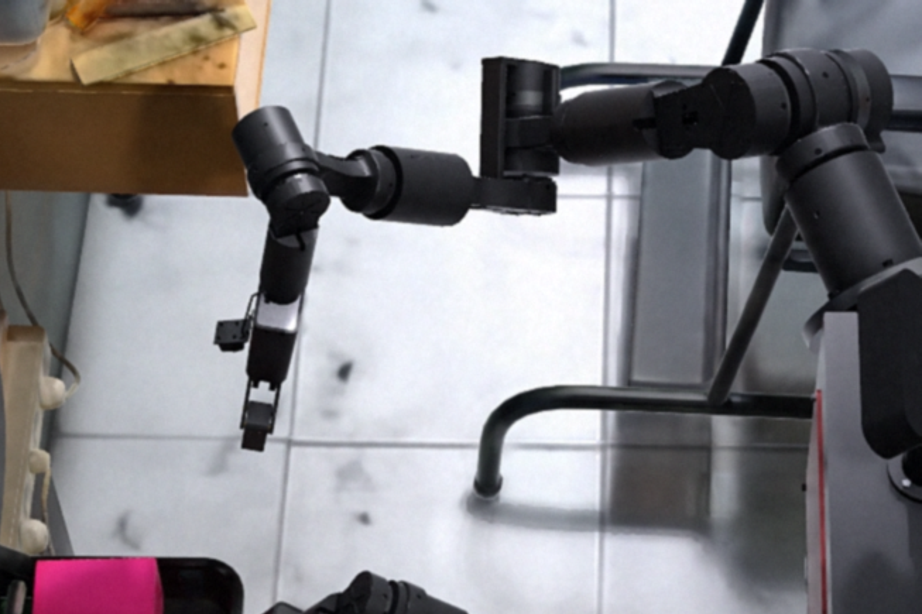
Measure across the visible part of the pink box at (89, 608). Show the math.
True span ≈ 13.6 cm
Endpoints: (32, 610), (163, 606)
Span in the image = √((163 - 32)² + (610 - 606)²) = 131 px
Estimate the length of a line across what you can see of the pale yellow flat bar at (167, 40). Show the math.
True span ≈ 18.9 cm
Endpoints: (76, 71), (251, 13)
Span in the image = √((251 - 76)² + (71 - 13)²) = 184 px
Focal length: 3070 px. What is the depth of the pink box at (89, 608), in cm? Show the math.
Depth = focal length · true span / span in the image = 3070 · 13.6 / 131 = 318.7 cm
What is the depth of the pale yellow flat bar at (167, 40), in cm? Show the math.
Depth = focal length · true span / span in the image = 3070 · 18.9 / 184 = 315.3 cm
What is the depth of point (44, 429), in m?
3.93
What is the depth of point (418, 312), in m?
4.05
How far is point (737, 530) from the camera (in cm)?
383.5
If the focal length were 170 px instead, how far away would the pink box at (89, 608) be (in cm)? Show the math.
Depth = focal length · true span / span in the image = 170 · 13.6 / 131 = 17.6 cm
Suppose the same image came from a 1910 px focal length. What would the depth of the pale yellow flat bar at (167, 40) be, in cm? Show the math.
Depth = focal length · true span / span in the image = 1910 · 18.9 / 184 = 196.2 cm
